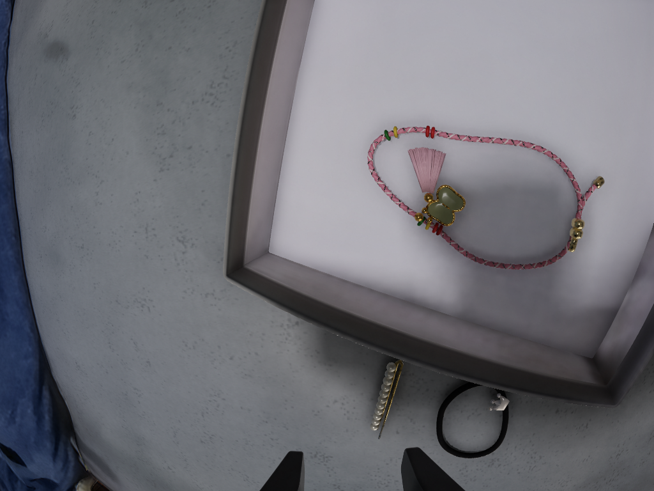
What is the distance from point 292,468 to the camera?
2.73 inches

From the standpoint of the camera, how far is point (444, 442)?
0.170 m

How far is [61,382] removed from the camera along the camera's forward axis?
0.398m

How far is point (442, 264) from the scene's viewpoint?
14.6 centimetres

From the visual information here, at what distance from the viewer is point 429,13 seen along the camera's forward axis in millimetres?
116

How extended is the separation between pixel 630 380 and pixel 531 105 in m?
0.129

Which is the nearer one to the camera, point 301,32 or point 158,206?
point 301,32

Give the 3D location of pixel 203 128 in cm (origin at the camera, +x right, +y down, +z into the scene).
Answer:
(-7.5, -7.1, 18.0)

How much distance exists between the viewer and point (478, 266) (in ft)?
0.457

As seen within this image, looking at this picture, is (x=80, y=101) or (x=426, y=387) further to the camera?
(x=80, y=101)

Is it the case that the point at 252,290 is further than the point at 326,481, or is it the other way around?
the point at 326,481

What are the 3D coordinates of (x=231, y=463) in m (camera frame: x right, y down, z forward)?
(-0.091, 0.208, 0.254)

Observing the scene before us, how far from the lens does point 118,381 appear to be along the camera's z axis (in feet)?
0.987

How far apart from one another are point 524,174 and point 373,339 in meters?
0.097

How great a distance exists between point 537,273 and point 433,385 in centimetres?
8.6

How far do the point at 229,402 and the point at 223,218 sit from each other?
0.149 metres

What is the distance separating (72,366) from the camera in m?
0.349
